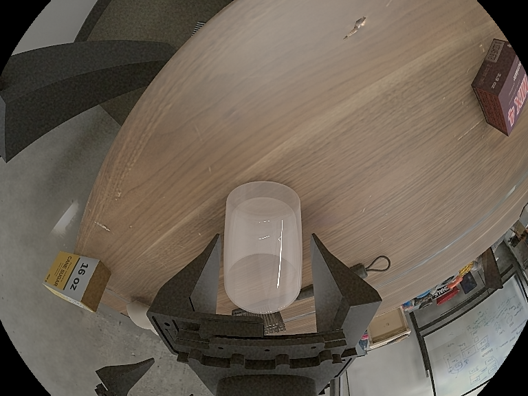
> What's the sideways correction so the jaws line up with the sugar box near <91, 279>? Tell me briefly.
Approximately 31.0 cm to the left.
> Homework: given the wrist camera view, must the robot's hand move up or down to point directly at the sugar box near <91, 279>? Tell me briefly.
Go down to aim at the sugar box near <91, 279>.
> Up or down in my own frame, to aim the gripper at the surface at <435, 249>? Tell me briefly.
Move the gripper down.
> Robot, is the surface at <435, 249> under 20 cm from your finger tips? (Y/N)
N
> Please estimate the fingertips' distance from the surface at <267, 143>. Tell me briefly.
It measures 7.7 cm.
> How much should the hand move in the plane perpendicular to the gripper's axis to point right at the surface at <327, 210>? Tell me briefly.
Approximately 6.4 cm to the right and 0.7 cm up.
